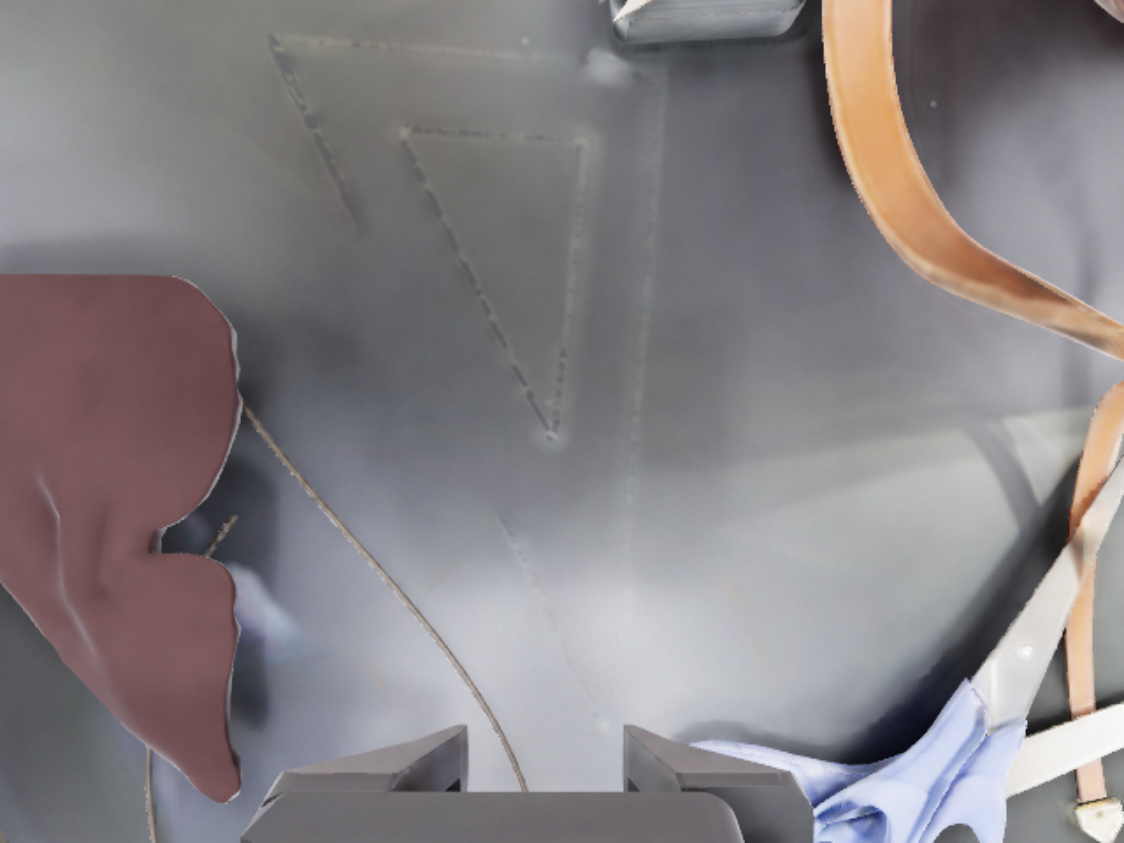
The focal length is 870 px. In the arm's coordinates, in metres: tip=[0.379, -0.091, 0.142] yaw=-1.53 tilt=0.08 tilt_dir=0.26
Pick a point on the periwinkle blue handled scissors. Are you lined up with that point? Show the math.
Periwinkle blue handled scissors: at (972, 756)
Spot straight below the gripper: (553, 650)
Gap right in the picture ≈ 0.127 m
Gap up in the picture ≈ -0.025 m
Picture right, in the arm's axes = (cos(yaw), sin(yaw)) = (cos(-1.53), sin(-1.53)) = (0.041, -0.999)
Picture up, in the arm's axes = (-sin(yaw), cos(yaw)) = (0.999, 0.041)
Move = gap right × picture right + gap up × picture up = 0.127 × (0.041, -0.999) + (-0.025) × (0.999, 0.041) = (-0.020, -0.128) m
Goal = tip + move = (0.379, -0.091) + (-0.020, -0.128) = (0.359, -0.219) m
Length of the move = √((-0.020)² + (-0.128)²) = 0.130 m
Lined up (within 0.02 m)? 0.130 ≥ 0.02, so no
